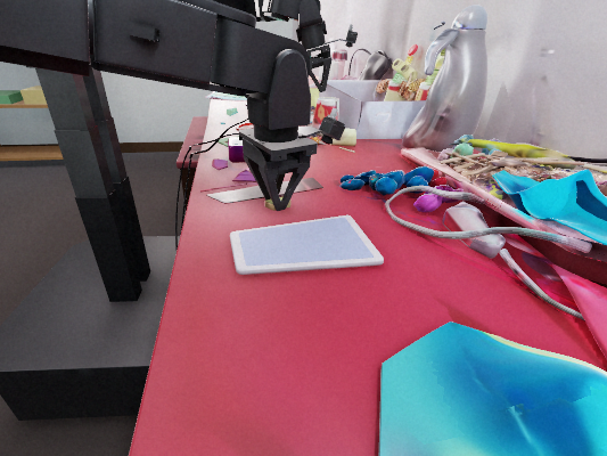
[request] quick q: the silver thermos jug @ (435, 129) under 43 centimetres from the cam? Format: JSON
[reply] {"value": false}
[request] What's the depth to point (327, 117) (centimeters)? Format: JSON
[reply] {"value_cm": 45}
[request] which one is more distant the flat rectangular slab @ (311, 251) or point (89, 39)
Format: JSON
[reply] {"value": "flat rectangular slab @ (311, 251)"}
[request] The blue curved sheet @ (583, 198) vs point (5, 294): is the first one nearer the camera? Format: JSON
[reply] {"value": true}
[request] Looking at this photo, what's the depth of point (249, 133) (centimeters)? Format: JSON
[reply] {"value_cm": 42}
